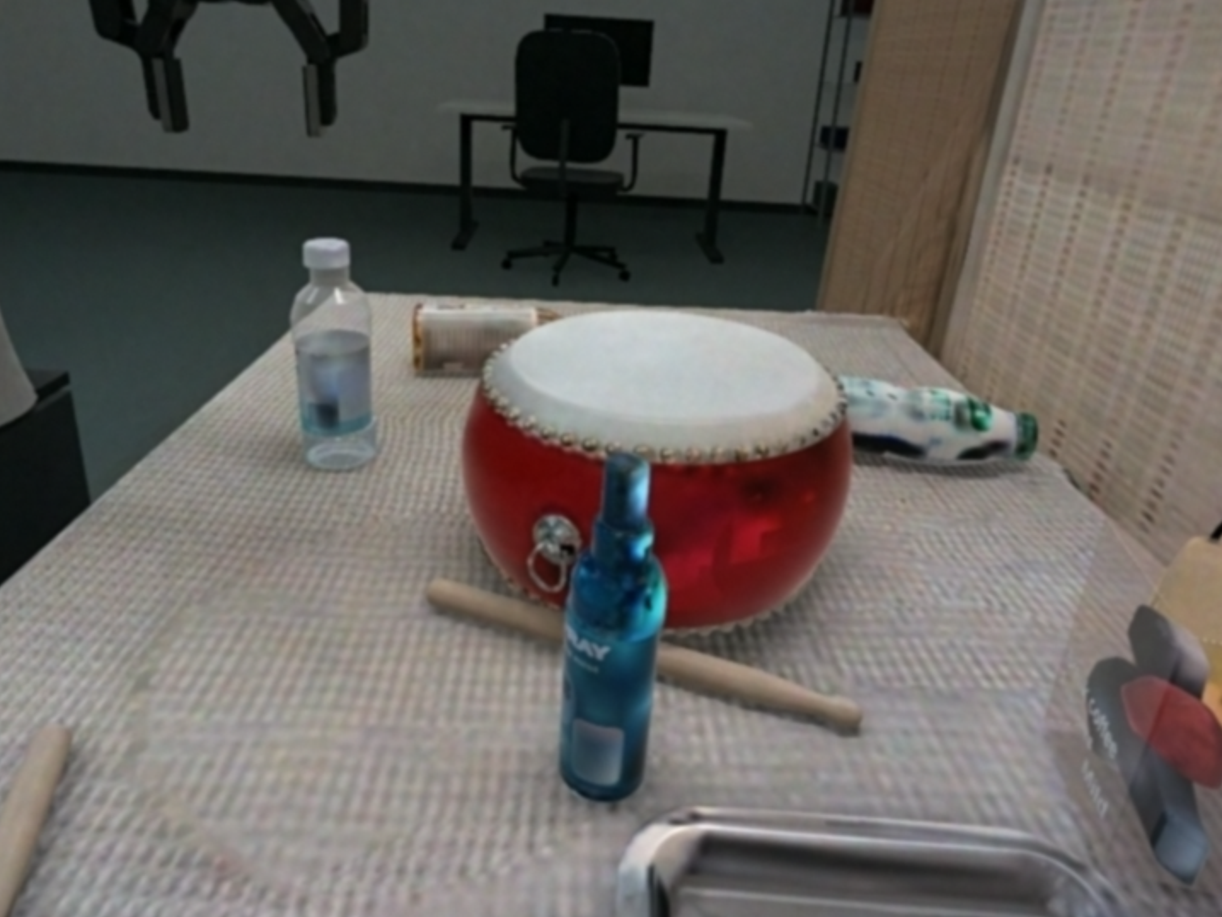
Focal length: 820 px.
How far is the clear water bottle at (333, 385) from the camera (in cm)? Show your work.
Physical size ≈ 14.7 cm
Endpoints: (328, 269), (337, 468)
Apparent size = √((337 − 328)² + (468 − 269)²) = 199 px
Depth = focal length × physical size ÷ apparent size = 820 × 14.7 ÷ 199 = 60.6 cm
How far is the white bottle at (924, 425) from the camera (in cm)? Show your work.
Physical size ≈ 6.0 cm
Endpoints: (920, 461), (929, 387)
Apparent size = √((929 − 920)² + (461 − 387)²) = 75 px
Depth = focal length × physical size ÷ apparent size = 820 × 6.0 ÷ 75 = 65.6 cm
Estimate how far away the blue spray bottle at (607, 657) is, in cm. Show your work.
Physical size ≈ 3.8 cm
Endpoints: (564, 653), (656, 663)
Apparent size = √((656 − 564)² + (663 − 653)²) = 93 px
Depth = focal length × physical size ÷ apparent size = 820 × 3.8 ÷ 93 = 33.5 cm
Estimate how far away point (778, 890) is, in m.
0.315
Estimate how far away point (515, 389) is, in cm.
45.7
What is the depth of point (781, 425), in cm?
42.4
